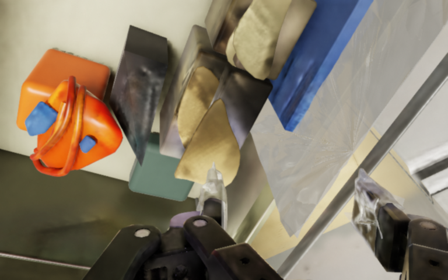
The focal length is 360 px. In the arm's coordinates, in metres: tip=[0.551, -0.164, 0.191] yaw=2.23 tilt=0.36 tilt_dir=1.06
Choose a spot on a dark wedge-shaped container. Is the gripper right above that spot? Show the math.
Dark wedge-shaped container: pixel (136, 78)
Spot straight below the gripper: (223, 42)
Offset right in the image: about -0.085 m
Offset up in the image: about -0.030 m
Image right, in the arm's axes = (cos(yaw), sin(yaw)) = (cos(2.23), sin(2.23)) = (-0.612, 0.790)
Image up, in the arm's axes = (-sin(yaw), cos(yaw)) = (-0.790, -0.612)
Move = offset right * image right + offset up * image up = -0.085 * (-0.612, 0.790) + (-0.030) * (-0.790, -0.612) = (0.076, -0.049) m
Goal = tip + move = (0.551, -0.164) + (0.076, -0.049) = (0.627, -0.213) m
Length of the move = sqrt(0.076^2 + (-0.049)^2) = 0.090 m
Lined up (within 0.02 m)? 0.090 >= 0.02, so no
